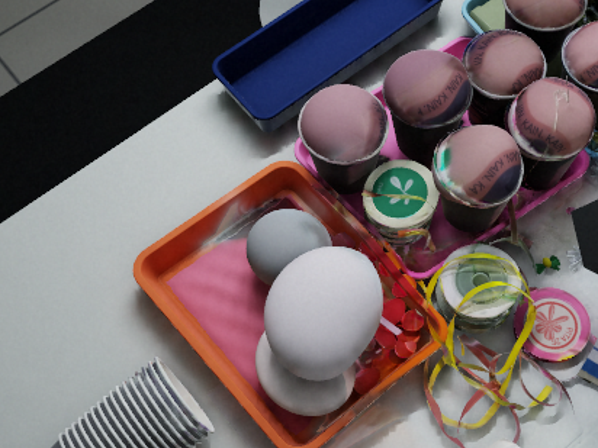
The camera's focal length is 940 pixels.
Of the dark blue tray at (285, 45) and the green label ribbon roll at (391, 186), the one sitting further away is the dark blue tray.
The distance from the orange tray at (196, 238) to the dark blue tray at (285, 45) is 236 mm.
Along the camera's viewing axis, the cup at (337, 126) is 803 mm out.
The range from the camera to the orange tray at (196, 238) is 876 mm.
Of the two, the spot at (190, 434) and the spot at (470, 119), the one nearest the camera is the spot at (190, 434).
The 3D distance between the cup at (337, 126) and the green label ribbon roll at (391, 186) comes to 78 mm.
